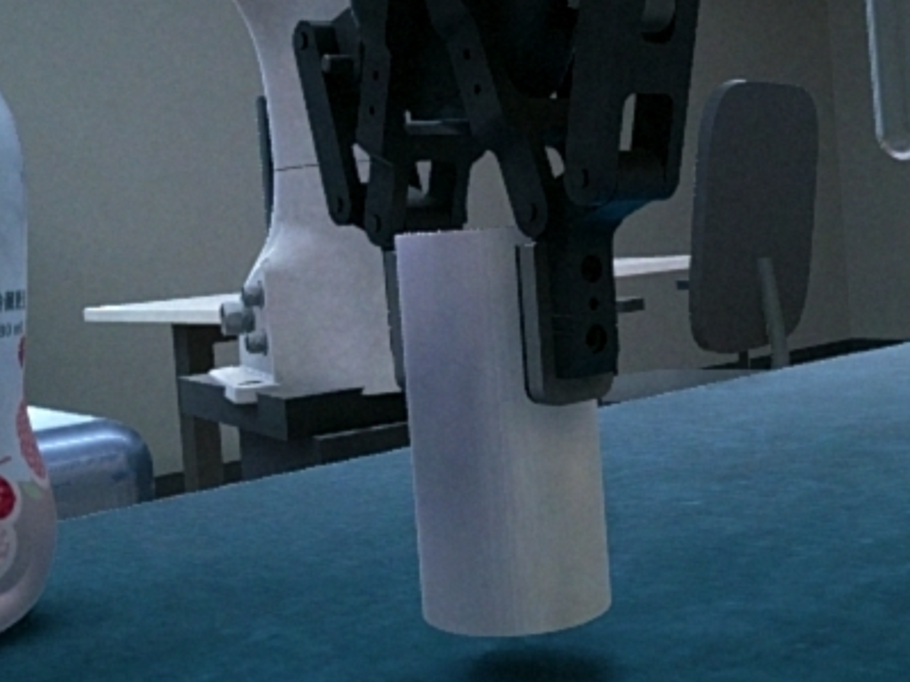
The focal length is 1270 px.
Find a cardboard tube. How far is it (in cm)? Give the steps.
Position in the image: (484, 550)
Endpoints: (488, 228), (519, 635)
Size in the image = √((519 - 488)² + (635 - 228)²) = 408 px
Physical size ≈ 9.5 cm
Depth = focal length · physical size / size in the image = 1270 · 9.5 / 408 = 29.6 cm
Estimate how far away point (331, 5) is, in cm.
76.5
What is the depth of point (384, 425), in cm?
76.3
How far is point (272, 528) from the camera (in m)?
0.501
